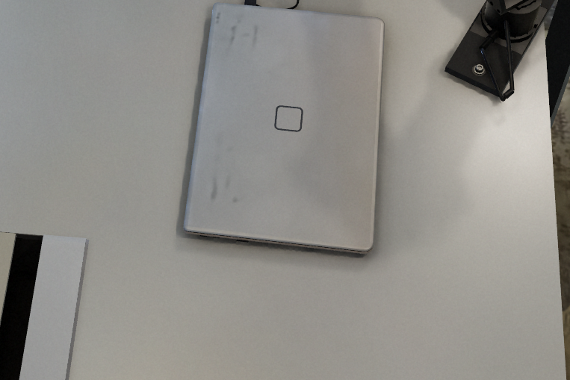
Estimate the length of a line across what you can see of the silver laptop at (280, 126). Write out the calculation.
Physical span ≈ 21.8 cm
Endpoints: (198, 118), (379, 136)
Apparent span = √((379 - 198)² + (136 - 118)²) = 182 px
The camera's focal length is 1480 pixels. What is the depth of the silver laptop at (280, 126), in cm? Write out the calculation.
Distance = focal length × physical span / apparent span = 1480 × 21.8 / 182 = 177.3 cm
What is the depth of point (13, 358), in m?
1.755
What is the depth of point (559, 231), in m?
2.848
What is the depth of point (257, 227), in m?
1.705
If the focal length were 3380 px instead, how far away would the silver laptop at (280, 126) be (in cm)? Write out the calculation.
Distance = focal length × physical span / apparent span = 3380 × 21.8 / 182 = 404.9 cm
